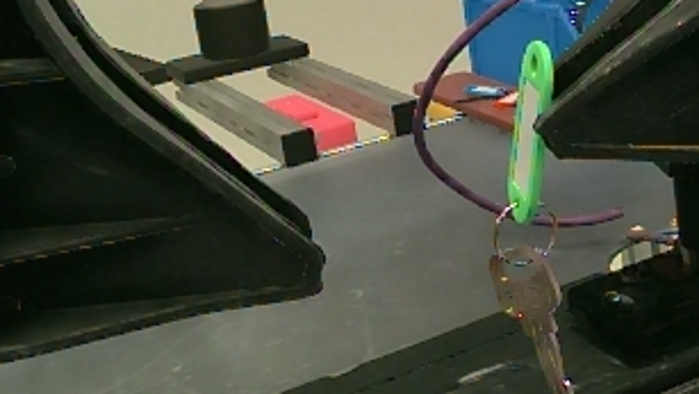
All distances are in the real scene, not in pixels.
1. How much distance lies between the point at (48, 322) and the point at (128, 110), point to point? No need to be exact.
5 cm.
2. Say the depth of the point at (376, 253). No need to be exact.
84 cm.
3. The point at (48, 322) or the point at (313, 358), farther from camera?
The point at (313, 358).
4. Which is closer to where the photo was taken from, the point at (625, 96) or the point at (417, 319)?
The point at (625, 96).
5. i need the depth for the point at (42, 146)
No need to be exact.
27 cm.
6. Between the point at (42, 146) and the point at (417, 319), what's the distance? No need to be exact.
47 cm.
7. Distance of the point at (128, 110) from the lens? No need to be exact.
27 cm.
